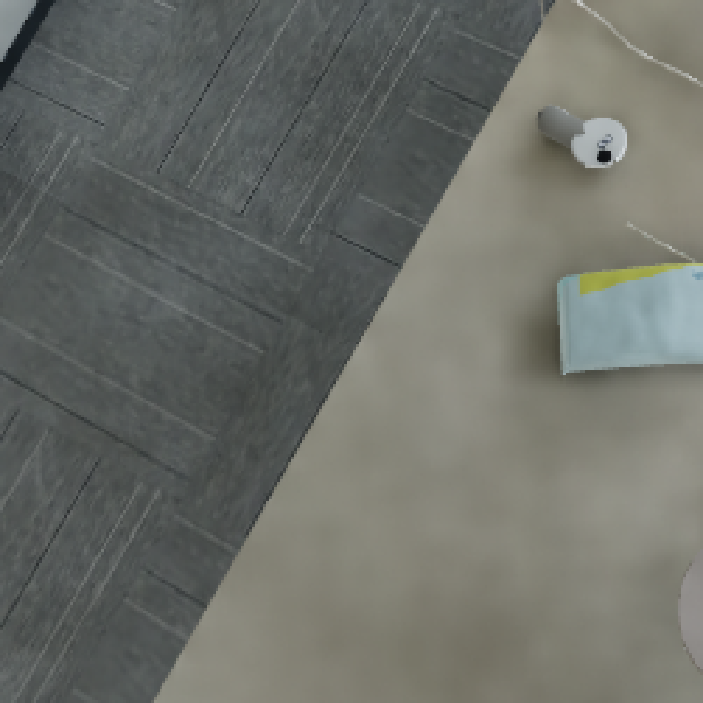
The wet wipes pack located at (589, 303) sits one hundred eighty-three centimetres from the camera.
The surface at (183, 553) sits two hundred sixty-nine centimetres from the camera.
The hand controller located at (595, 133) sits one hundred ninety-one centimetres from the camera.
